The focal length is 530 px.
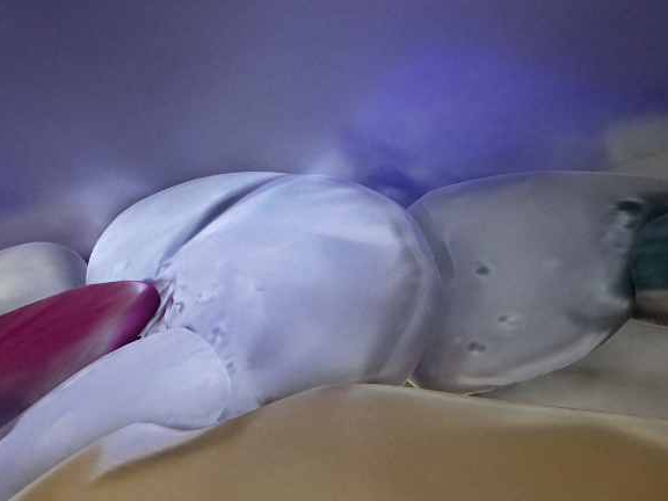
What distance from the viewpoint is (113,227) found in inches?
17.84

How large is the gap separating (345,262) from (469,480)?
0.424 ft

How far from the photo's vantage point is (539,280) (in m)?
0.262

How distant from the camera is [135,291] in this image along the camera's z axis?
28.2cm

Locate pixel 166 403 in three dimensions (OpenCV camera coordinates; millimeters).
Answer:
(-68, 62, 211)

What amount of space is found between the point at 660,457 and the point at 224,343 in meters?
0.166

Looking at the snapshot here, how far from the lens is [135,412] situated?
210mm

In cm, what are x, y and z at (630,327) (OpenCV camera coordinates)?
(14.9, 3.9, 27.4)

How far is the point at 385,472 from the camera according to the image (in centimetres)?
15.5

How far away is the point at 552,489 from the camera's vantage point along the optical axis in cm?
13.9

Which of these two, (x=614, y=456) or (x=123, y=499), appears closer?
(x=614, y=456)

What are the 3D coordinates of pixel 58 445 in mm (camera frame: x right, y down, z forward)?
(-109, 77, 205)

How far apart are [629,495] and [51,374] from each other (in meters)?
0.238

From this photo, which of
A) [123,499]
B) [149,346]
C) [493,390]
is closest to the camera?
[123,499]

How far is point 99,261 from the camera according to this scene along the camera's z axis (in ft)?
1.344

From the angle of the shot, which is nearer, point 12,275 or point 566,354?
point 566,354

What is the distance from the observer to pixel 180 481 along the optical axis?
16.8cm

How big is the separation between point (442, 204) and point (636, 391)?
0.155 m

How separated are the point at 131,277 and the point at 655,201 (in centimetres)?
32.6

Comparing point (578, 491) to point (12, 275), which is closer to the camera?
point (578, 491)

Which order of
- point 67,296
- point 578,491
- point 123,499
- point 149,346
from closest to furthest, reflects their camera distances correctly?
point 578,491 → point 123,499 → point 149,346 → point 67,296

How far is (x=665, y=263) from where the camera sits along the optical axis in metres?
0.254

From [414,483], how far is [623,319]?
0.169 m
